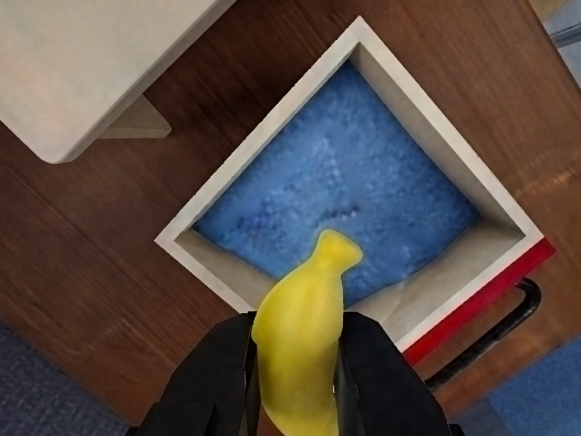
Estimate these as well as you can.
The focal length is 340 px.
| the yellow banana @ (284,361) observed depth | 8.0 cm |
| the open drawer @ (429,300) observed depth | 15.0 cm |
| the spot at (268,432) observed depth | 26.5 cm |
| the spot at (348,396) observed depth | 6.6 cm |
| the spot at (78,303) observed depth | 24.2 cm |
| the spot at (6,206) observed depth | 22.6 cm |
